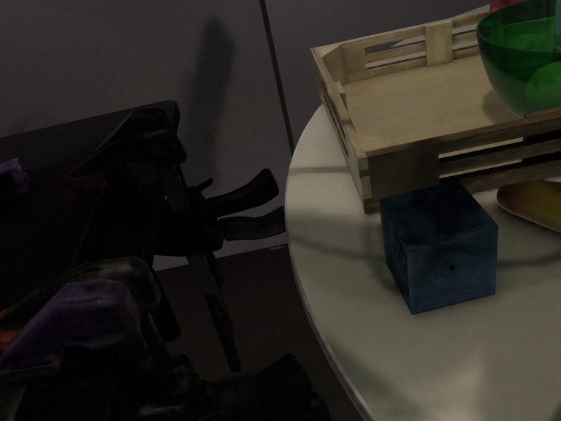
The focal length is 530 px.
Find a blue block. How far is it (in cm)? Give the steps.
Position in the image: (435, 251)
Opposite edges: (427, 187), (456, 303)
Size in pixels = √((456 - 427)² + (303 - 187)²) = 120 px
Real size ≈ 7.6 cm
Distance from the camera = focal length · real size / size in pixels = 530 · 7.6 / 120 = 33.6 cm
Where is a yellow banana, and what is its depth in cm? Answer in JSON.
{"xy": [546, 204], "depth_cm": 35.2}
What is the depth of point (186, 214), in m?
0.484
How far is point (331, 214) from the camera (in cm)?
43.4
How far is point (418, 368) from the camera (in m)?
0.295
